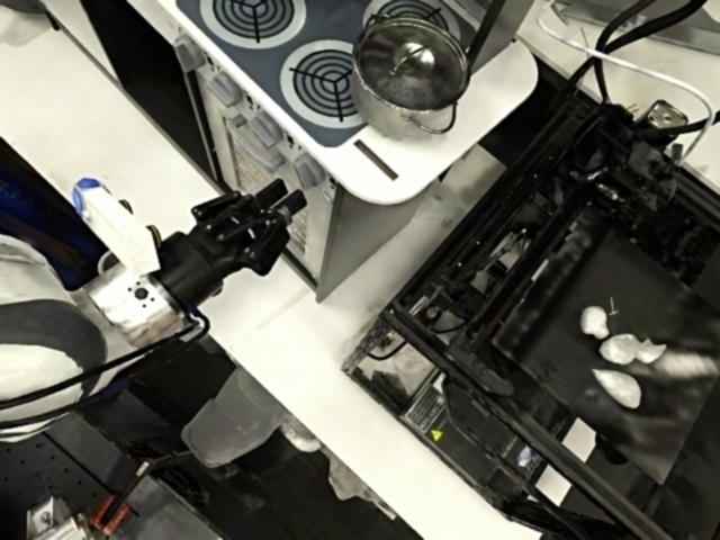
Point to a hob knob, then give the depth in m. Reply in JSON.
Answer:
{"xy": [304, 162], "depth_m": 0.525}

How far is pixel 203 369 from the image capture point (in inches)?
68.23

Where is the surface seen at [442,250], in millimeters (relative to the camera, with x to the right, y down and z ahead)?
(90, -21, 512)

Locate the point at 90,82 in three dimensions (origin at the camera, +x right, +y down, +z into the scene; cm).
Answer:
(-61.1, -42.5, 106.4)

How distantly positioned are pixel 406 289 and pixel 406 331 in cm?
4.4

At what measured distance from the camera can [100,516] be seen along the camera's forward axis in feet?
1.999

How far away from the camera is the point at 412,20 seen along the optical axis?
1.595 ft

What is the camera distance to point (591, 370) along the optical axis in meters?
0.539

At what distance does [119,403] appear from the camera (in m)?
1.659

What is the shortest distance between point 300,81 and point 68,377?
0.364m

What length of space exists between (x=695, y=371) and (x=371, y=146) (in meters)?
0.464

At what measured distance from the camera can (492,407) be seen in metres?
0.463

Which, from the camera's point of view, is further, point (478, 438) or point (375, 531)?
point (375, 531)

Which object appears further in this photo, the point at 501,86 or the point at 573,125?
the point at 573,125

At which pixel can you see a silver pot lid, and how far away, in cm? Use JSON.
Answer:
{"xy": [410, 69], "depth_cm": 47.3}

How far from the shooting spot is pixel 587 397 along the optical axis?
1.734 feet

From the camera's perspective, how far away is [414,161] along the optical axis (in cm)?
49.7

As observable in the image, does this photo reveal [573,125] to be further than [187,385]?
No

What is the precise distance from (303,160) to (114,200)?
19.7cm
